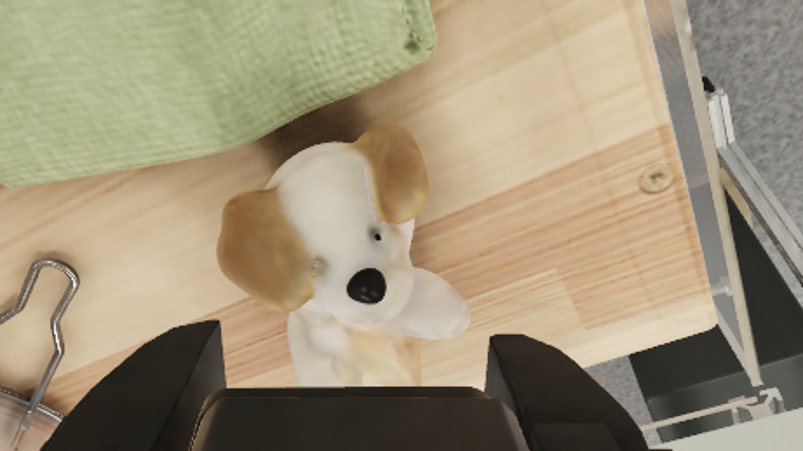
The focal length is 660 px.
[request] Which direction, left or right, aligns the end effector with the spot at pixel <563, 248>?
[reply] right
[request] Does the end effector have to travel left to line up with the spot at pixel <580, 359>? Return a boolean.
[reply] false
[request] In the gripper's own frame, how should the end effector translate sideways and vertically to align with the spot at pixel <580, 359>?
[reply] right by 2.8 in and down by 1.3 in
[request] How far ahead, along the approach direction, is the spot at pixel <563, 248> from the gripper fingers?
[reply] ~1.9 in
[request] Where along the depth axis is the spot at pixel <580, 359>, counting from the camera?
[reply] ~8.1 in
